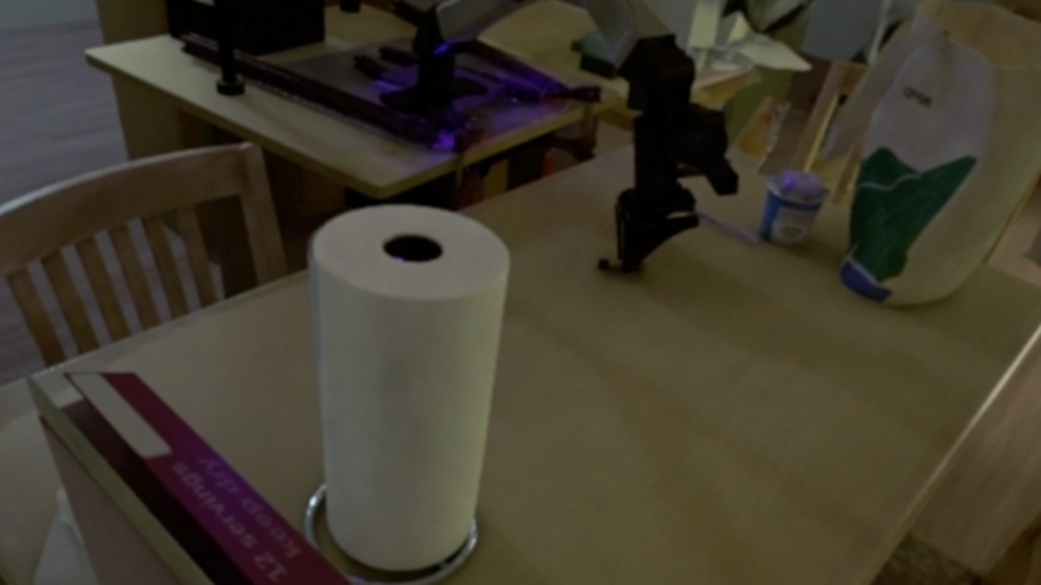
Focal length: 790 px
Could you tell me whether the paper towel roll at (435, 378) would fit into a gap 6.3 cm wide? No.
Compute the norm of the vector from the white bag at (988, 143) to the paper towel roll at (435, 378). (in centimeters) 81.5 cm.
What is the true length of the paper towel roll at (435, 378), not its size in pixels? (in centimeters) 29.9 cm.
